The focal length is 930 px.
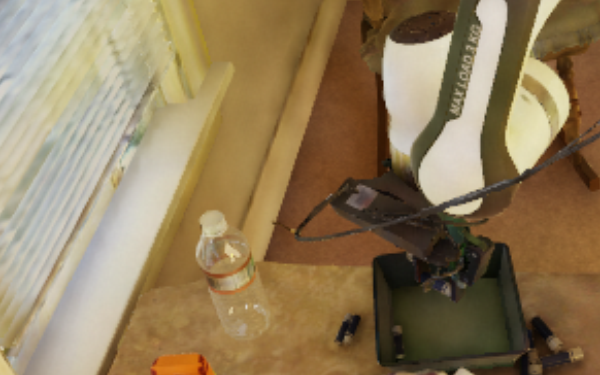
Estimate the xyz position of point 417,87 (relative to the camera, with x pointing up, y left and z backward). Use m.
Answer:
(0.094, -0.110, -0.865)

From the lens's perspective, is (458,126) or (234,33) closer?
(458,126)

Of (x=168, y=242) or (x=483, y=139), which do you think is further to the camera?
(x=168, y=242)

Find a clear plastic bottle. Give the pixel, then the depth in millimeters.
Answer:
(250,299), 1133 millimeters

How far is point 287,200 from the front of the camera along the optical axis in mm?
2214

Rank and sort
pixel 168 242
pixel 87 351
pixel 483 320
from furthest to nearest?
pixel 168 242, pixel 87 351, pixel 483 320

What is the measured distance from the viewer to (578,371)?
1.058 meters

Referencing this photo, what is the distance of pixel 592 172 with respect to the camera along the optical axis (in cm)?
202.2

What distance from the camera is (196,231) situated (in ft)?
5.704

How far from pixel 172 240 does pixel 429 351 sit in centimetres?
61.6

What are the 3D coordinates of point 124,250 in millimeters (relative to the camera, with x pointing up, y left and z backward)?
(-95, 264, -1420)

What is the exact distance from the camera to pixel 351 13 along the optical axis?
2763mm

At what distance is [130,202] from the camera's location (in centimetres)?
149.6

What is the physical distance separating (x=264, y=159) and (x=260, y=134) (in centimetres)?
5.8

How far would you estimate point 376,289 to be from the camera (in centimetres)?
114.0

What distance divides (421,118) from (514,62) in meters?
0.184

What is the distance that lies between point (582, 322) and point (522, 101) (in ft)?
1.325

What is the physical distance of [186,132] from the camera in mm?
1601
